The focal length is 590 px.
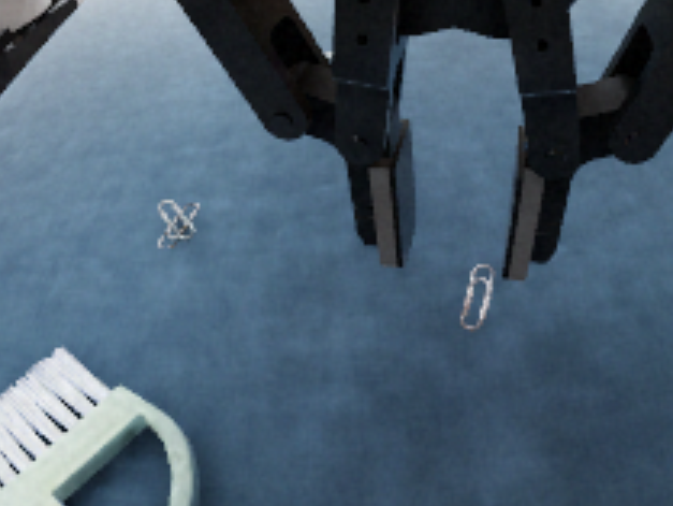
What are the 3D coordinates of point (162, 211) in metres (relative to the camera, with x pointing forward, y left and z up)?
(0.234, 0.072, 0.017)

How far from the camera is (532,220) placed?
13.9 centimetres

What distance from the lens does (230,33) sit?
12.2cm

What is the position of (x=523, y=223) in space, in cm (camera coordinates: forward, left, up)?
(14.0, -4.6, 0.6)

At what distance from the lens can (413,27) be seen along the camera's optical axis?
0.368 feet

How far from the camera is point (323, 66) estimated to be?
0.476 ft

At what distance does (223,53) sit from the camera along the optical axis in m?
0.126

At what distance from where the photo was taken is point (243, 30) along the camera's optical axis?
0.121 metres

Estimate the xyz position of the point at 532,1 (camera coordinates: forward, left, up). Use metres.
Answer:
(0.097, -0.038, 0.045)

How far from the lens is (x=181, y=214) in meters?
0.231

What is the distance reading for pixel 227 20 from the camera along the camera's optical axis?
12.0 cm

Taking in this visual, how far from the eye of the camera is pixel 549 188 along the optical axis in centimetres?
13.5
